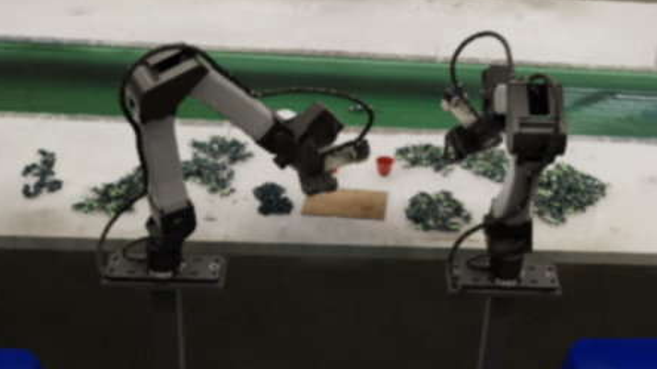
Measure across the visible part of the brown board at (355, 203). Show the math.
Actual size ~ 16.7 cm
Edge pixels: (304, 200), (386, 206)
Size in the image = sqrt((386 - 304)**2 + (206 - 200)**2) = 82 px
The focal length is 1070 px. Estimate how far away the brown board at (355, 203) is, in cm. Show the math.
Distance = focal length * actual size / size in the image = 1070 * 16.7 / 82 = 217.9 cm
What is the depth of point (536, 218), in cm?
218.5
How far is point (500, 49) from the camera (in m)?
2.837
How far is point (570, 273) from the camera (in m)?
3.212
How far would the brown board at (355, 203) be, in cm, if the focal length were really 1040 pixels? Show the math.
Distance = focal length * actual size / size in the image = 1040 * 16.7 / 82 = 211.8 cm
